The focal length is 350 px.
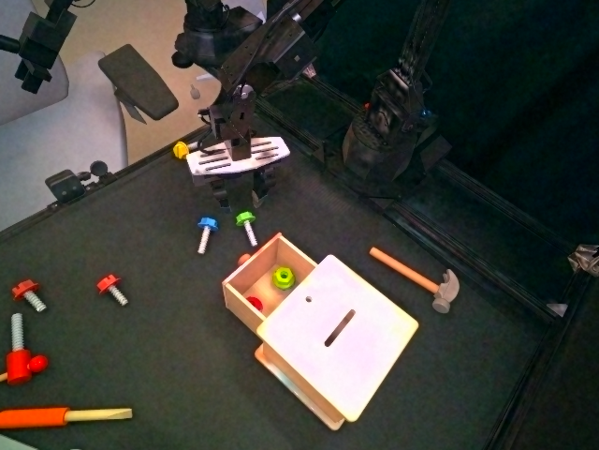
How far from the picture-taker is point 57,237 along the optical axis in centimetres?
58.1

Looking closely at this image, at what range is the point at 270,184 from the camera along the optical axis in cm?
55.4

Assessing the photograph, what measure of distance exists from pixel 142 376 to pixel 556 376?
581 millimetres

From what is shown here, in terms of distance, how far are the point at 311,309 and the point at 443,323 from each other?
10.11 inches

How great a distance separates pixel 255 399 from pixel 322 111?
2.078 ft

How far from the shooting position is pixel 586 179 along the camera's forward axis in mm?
589

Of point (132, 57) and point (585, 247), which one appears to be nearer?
point (585, 247)

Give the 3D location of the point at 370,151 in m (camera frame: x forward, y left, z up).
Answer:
(0.628, -0.126, 0.131)

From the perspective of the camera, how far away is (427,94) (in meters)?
0.76

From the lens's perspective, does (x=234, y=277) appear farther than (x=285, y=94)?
No

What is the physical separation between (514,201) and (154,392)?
2.374 ft

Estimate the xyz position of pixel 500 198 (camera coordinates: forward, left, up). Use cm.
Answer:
(72.1, -41.1, 5.5)

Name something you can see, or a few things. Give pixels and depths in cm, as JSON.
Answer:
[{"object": "orange screwdriver", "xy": [47, 418], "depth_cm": 42.6}, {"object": "green screw", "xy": [246, 219], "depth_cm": 61.1}, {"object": "wooden box", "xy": [360, 328], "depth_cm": 43.8}, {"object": "red screw", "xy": [104, 287], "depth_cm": 51.6}, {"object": "hammer", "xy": [445, 297], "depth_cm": 57.0}]

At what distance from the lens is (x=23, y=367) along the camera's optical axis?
45.2cm

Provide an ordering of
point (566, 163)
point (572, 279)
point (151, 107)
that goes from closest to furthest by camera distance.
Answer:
point (566, 163) < point (572, 279) < point (151, 107)

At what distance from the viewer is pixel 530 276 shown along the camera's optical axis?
64.2 centimetres

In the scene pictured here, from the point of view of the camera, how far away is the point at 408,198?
71.5 centimetres

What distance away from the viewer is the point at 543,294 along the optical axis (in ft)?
2.04
